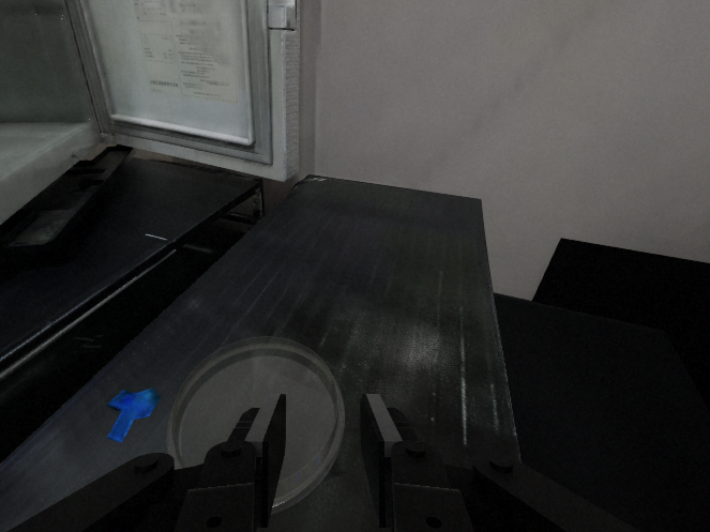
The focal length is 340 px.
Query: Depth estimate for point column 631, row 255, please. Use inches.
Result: From the viewpoint of this photo, point column 631, row 255 is 19.4 in away.
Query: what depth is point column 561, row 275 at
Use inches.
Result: Judging by eye, point column 561, row 275 is 20.9 in from the camera.
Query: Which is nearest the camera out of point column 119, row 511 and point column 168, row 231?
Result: Between point column 119, row 511 and point column 168, row 231, the lens is nearest to point column 119, row 511.
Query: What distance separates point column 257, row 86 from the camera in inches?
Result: From where the picture was taken, point column 257, row 86 is about 13.6 in away.
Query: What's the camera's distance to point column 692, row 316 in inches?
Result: Along the camera's viewing axis, point column 692, row 316 is 20.6 in out.
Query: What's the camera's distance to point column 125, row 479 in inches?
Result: Judging by eye, point column 125, row 479 is 2.9 in from the camera.
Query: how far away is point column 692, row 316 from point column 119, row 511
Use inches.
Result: Going straight from point column 119, row 511 to point column 692, row 316 covers 26.4 in.
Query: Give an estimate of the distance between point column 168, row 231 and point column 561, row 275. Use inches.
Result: As the crow flies, point column 168, row 231 to point column 561, row 275 is 21.0 in.
